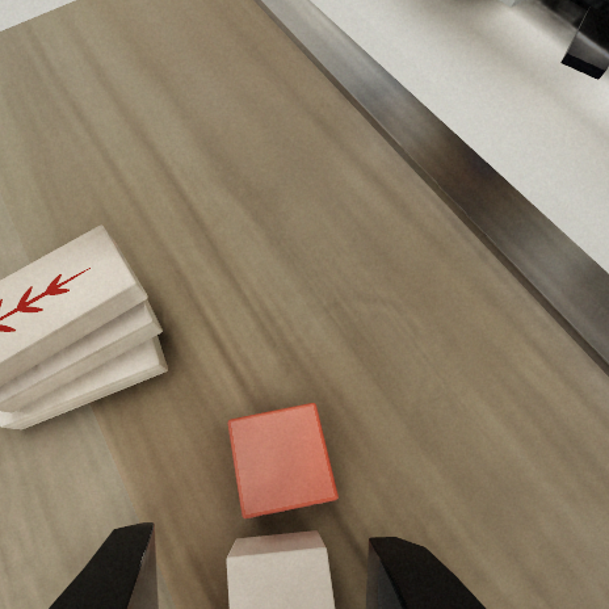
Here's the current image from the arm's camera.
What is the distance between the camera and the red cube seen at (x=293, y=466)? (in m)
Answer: 0.12 m
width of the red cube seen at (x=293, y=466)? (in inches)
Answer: 1 in
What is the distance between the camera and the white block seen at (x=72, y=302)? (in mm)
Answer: 131 mm
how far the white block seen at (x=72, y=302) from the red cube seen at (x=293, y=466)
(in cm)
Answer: 9 cm
